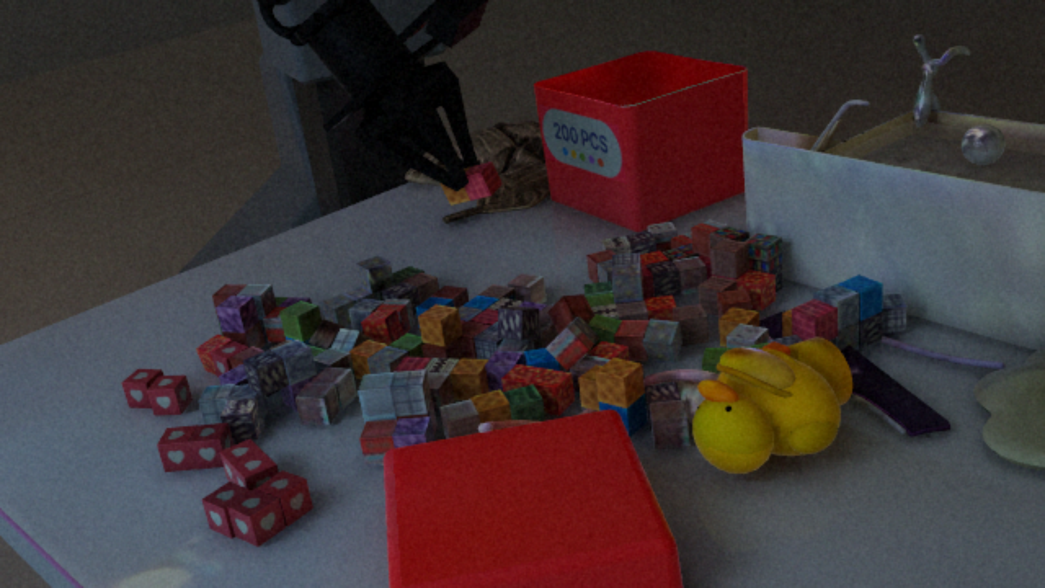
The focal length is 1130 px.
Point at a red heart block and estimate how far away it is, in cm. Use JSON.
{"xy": [133, 396], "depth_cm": 77.8}
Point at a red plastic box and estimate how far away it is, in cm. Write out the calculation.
Position in the image: (611, 129)
Endpoints: (545, 156), (747, 125)
Apparent span = √((747 − 545)² + (156 − 125)²) = 204 px
True span ≈ 18.2 cm
Distance = focal length × true span / apparent span = 1130 × 18.2 / 204 = 100.8 cm
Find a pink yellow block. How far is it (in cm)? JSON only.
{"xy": [482, 187], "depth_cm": 85.8}
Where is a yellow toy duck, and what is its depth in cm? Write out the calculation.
Position in the image: (766, 384)
Endpoints: (762, 346), (780, 455)
Apparent span = √((780 − 762)² + (455 − 346)²) = 110 px
True span ≈ 6.2 cm
Distance = focal length × true span / apparent span = 1130 × 6.2 / 110 = 63.7 cm
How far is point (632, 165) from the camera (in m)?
0.93
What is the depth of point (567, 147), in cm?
100.1
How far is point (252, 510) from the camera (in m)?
0.61
